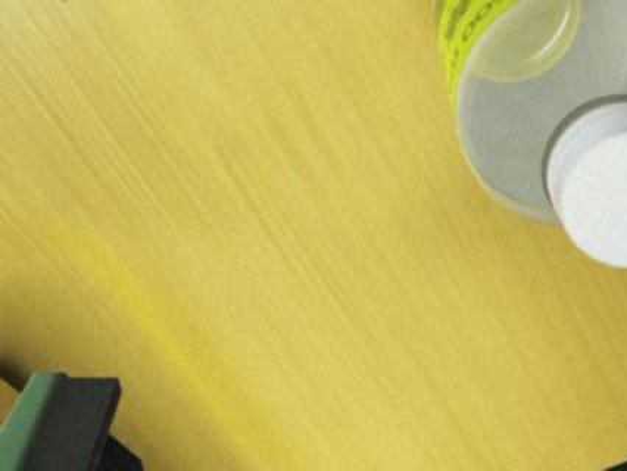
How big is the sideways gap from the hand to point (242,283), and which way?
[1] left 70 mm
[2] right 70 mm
1
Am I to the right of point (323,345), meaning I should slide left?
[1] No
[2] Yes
2
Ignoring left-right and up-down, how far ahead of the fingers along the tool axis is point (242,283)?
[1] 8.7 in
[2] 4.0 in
1
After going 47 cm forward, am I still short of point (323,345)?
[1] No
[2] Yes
1
